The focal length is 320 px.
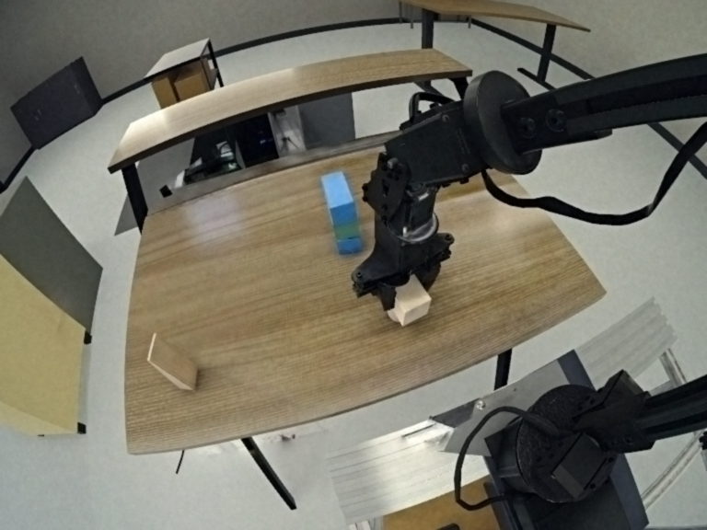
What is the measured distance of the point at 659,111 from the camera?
0.197ft

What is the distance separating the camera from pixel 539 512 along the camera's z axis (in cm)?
18.2

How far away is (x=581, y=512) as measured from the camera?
0.170 meters

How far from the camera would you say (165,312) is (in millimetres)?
380

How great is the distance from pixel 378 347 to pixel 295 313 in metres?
0.105

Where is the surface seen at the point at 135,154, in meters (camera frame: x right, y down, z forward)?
(-0.332, -0.169, 0.394)

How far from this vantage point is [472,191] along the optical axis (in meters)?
0.470

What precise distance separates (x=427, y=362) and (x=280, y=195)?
33.6 cm

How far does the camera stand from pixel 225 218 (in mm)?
476

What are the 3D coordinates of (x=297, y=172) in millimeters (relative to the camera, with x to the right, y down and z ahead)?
(-95, -157, 528)

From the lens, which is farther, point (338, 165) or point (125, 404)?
point (338, 165)

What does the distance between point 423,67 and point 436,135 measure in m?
0.467

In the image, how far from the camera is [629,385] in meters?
0.164

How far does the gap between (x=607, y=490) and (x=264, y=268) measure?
1.519 feet

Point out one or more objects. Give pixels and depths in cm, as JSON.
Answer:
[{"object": "blue rectangular block", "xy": [335, 190], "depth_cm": 35.5}, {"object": "green block", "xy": [346, 230], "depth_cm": 38.0}]

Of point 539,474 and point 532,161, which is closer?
point 532,161

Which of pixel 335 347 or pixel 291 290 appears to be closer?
pixel 335 347

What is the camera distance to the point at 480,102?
0.373ft
